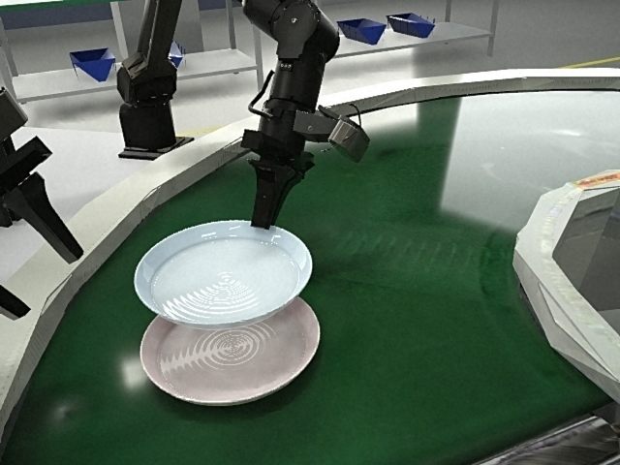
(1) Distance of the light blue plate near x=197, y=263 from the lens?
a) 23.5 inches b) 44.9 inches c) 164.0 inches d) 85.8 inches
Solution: a) 23.5 inches
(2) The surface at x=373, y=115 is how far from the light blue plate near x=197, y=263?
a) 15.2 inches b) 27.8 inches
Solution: b) 27.8 inches
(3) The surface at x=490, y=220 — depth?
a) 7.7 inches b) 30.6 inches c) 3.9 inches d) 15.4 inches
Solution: b) 30.6 inches
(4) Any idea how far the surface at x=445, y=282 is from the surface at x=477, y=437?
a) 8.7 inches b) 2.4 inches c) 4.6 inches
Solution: a) 8.7 inches
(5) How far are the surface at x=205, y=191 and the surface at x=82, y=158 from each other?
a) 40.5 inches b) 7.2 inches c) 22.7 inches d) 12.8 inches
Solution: d) 12.8 inches
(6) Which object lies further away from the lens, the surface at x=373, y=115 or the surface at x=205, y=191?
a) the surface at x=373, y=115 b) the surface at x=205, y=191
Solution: a) the surface at x=373, y=115
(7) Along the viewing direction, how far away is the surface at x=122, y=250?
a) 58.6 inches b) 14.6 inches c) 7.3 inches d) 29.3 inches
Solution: d) 29.3 inches
